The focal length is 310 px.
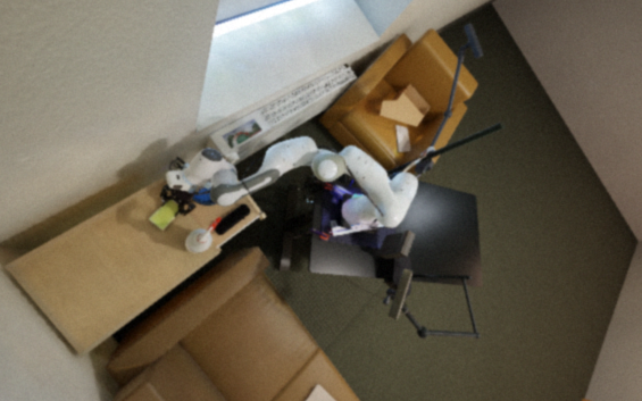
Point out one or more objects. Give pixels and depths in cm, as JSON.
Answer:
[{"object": "cardboard box", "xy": [398, 109], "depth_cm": 218.9}, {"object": "black elongated case", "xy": [222, 224], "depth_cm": 135.3}, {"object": "spray bottle", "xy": [193, 245], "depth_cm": 112.7}]

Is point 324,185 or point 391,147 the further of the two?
point 391,147

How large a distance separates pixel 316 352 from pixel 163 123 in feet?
4.550

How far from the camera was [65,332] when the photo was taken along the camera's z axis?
1.060 meters

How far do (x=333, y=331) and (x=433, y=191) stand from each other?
121.4cm

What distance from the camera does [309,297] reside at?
7.318 feet

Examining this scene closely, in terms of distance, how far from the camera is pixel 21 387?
2.405 ft

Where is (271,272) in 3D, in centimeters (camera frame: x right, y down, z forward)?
(-33.9, 48.9, 214.4)

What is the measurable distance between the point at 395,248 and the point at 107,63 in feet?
4.154

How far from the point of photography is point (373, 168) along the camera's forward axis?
3.848ft

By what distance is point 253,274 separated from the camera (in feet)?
4.593

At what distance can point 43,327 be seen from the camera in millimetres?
1023

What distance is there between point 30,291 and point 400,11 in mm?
2098

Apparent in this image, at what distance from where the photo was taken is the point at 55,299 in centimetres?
106.4

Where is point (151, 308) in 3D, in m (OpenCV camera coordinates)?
(-0.970, 0.618, 1.804)

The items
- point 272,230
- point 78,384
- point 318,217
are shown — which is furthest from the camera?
point 272,230

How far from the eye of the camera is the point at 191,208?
121.4 cm

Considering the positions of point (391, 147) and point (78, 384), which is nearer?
point (78, 384)
